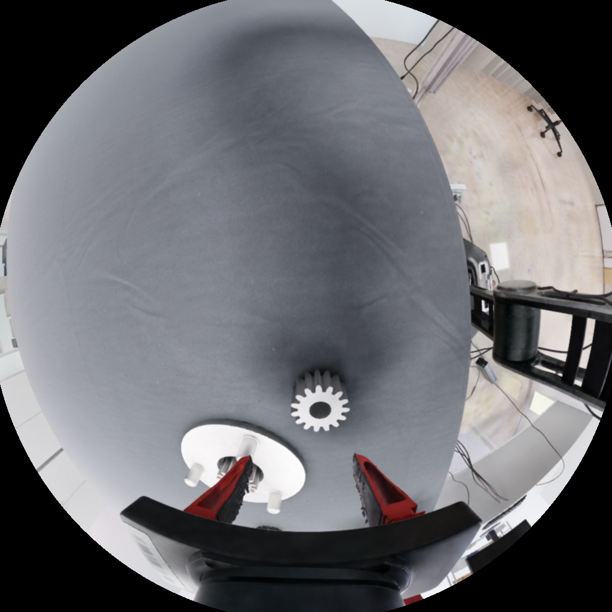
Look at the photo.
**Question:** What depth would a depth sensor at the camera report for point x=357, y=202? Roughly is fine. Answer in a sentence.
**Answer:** I'd estimate 14 centimetres.

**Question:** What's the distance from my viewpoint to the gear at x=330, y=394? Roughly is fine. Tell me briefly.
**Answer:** 14 centimetres or so.

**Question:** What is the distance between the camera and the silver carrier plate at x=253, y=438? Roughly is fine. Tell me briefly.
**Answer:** Roughly 17 centimetres.

